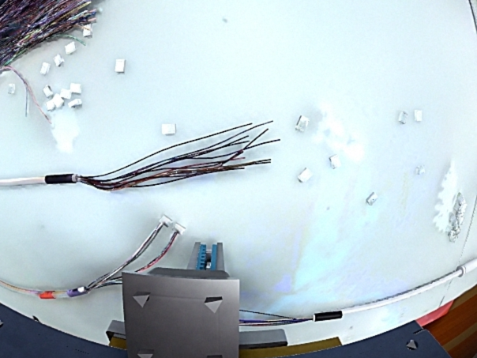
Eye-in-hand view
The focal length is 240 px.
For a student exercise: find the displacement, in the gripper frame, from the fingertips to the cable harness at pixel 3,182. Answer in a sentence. To touch the cable harness at pixel 3,182, the robot must shift its gripper 190 millimetres to the left, 38 millimetres up and 6 millimetres forward.
